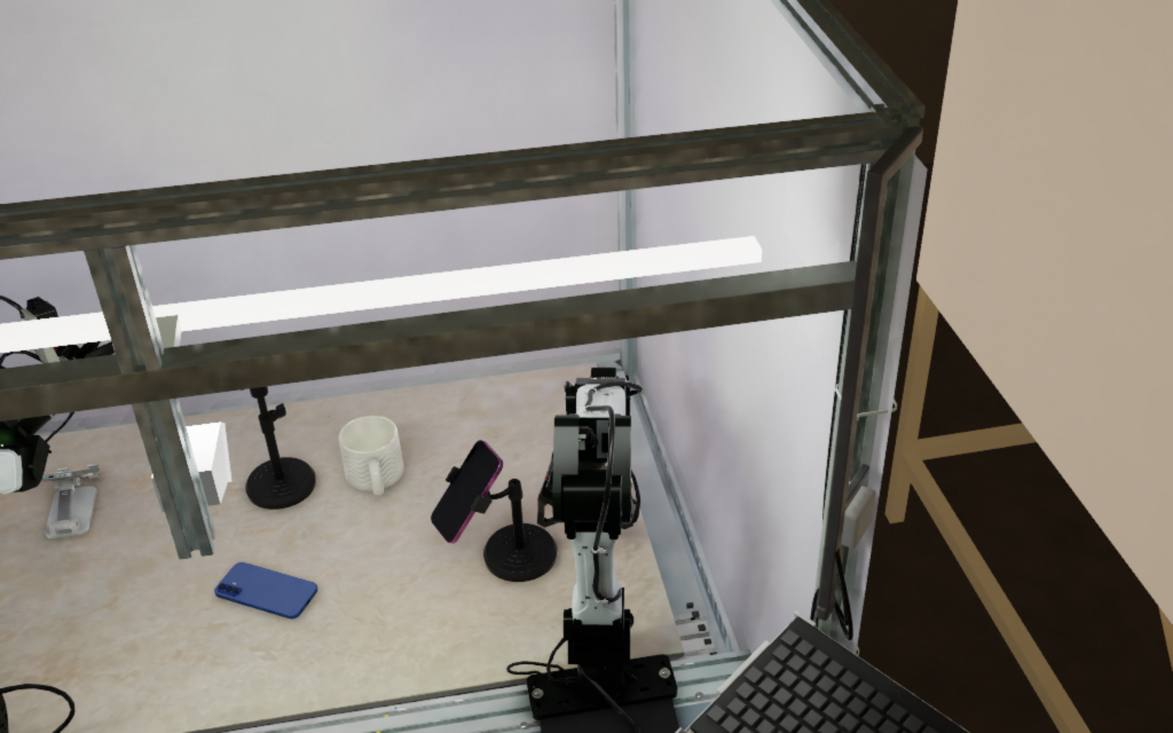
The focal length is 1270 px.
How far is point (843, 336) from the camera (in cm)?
112.8
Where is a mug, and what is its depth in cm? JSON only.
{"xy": [362, 443], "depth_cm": 213.5}
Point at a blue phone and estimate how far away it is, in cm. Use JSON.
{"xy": [260, 585], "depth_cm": 191.1}
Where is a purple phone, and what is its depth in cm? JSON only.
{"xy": [486, 466], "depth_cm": 181.9}
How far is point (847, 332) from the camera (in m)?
1.118
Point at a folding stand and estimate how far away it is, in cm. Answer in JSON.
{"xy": [61, 518], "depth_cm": 201.6}
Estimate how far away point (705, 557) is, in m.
2.016
